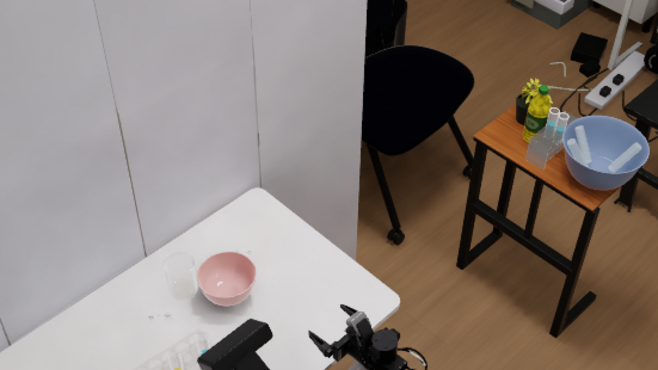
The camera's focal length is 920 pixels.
Does the camera see the stool near column 649, row 109 from a shorter distance than the pink bowl near column 220, row 279? Answer yes or no.

no

State how much farther from the camera the office chair near column 399, row 122 is than the clear beaker near column 182, row 270.

82 cm

How far is it from the point at column 623, row 213 over to the oil bottle near column 530, row 129?

92 cm

Between the pink bowl near column 220, row 279 and the clear beaker near column 182, row 270, how far is it?

10 cm

Farther one, the point at column 1, row 226 or the basin near column 590, row 154?

the basin near column 590, row 154

i need the depth for the point at column 99, row 282

236 cm

Farther one, the point at column 393, row 298 or the oil bottle near column 530, row 129?

the oil bottle near column 530, row 129

